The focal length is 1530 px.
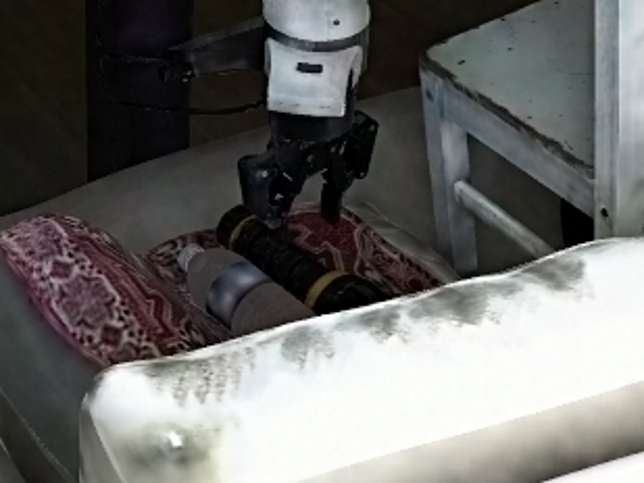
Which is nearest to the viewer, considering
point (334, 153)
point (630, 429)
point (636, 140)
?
point (630, 429)

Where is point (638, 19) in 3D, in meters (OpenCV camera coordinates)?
(0.244, -0.171, 1.208)

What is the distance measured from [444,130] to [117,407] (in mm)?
732

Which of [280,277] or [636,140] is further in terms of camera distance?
[280,277]

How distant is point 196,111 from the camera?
1.28m

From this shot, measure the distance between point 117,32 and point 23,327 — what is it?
0.58m

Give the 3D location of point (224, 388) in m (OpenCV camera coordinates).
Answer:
(-0.057, 0.085, 0.886)

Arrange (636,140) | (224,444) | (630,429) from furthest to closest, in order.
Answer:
(636,140) → (630,429) → (224,444)

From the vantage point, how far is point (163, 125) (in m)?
1.92

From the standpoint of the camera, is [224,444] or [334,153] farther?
[334,153]

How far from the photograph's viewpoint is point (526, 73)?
1.44 metres

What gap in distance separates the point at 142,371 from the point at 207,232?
0.64 meters

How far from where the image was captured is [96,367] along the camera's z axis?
127.7cm

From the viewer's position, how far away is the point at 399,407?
91.8 cm

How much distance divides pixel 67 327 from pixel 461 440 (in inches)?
17.52

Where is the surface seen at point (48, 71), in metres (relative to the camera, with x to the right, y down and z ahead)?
(-0.506, -0.315, 2.835)

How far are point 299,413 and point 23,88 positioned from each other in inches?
78.98

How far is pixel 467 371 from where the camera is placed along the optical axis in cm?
94.8

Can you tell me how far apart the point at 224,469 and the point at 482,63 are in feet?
2.32

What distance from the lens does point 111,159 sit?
189.2 centimetres

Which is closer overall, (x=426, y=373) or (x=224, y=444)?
(x=224, y=444)

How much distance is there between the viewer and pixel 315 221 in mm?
1498

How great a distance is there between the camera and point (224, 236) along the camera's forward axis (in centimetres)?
147.2
